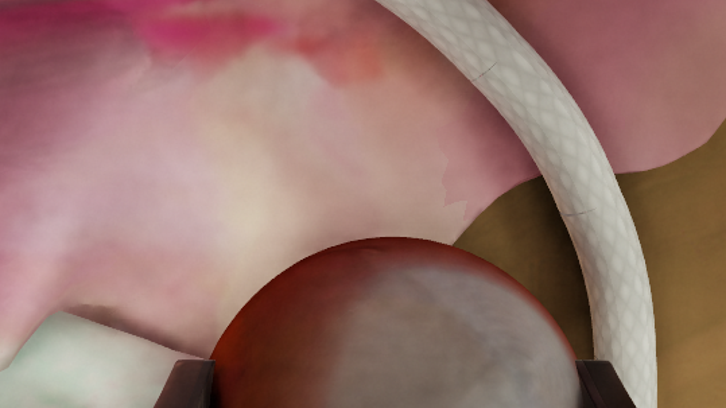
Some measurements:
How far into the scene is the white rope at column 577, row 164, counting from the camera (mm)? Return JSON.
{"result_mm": 163}

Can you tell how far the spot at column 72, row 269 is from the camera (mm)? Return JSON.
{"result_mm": 163}

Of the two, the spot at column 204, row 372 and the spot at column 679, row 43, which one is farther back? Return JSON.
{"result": "spot at column 679, row 43"}

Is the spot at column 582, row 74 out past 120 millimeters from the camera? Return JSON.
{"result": true}

